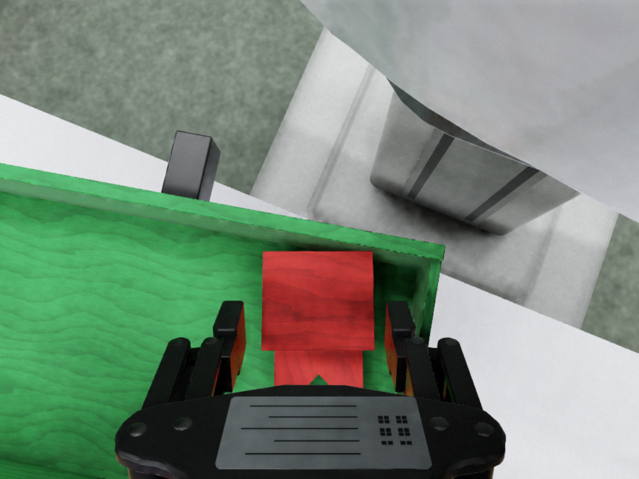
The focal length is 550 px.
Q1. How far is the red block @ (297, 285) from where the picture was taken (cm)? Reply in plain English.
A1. Estimated at 22 centimeters.

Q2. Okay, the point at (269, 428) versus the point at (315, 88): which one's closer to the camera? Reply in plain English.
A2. Looks like the point at (269, 428).

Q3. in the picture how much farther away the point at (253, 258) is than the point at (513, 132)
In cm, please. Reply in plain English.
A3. Around 19 centimeters deeper.

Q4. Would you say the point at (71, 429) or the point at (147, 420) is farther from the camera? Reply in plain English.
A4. The point at (71, 429) lies farther out.

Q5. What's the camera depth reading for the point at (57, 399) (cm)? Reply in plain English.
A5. I'd say 24 centimeters.

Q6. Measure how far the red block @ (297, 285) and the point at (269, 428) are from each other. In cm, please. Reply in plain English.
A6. Around 9 centimeters.

